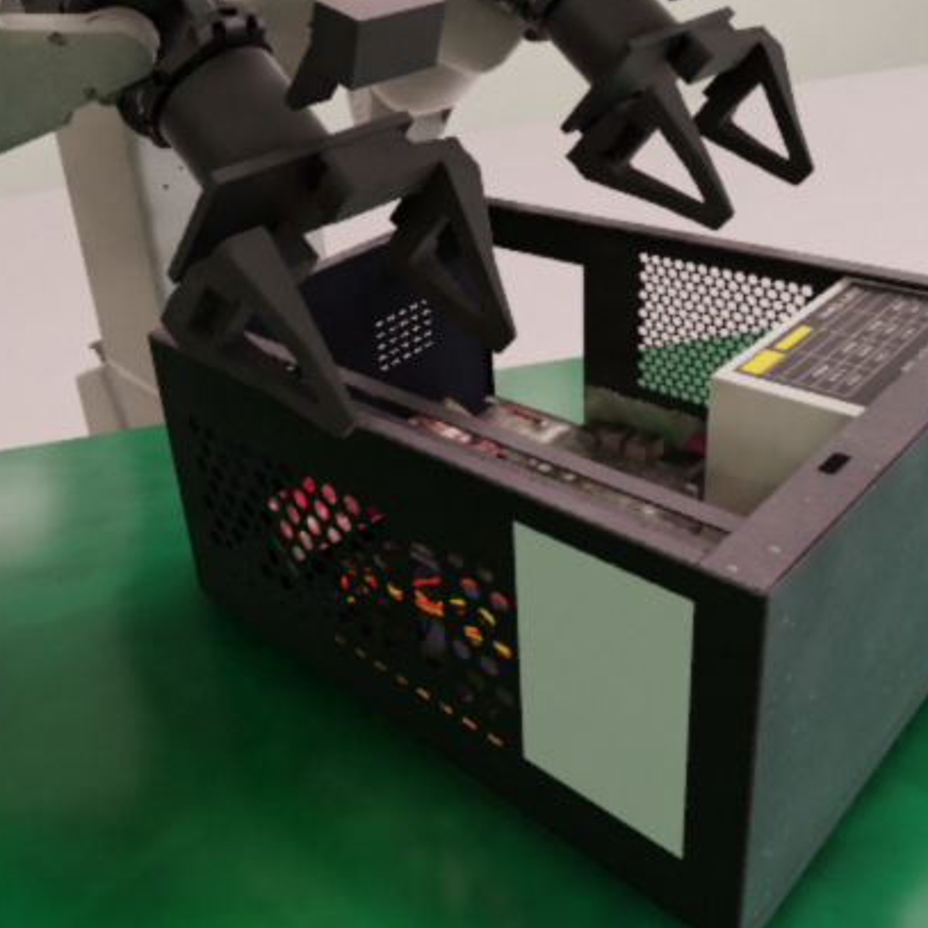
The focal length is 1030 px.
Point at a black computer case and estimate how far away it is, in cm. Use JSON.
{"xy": [692, 666], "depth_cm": 34.5}
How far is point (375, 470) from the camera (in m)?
0.439
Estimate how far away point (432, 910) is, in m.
0.422
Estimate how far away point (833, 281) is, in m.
0.541
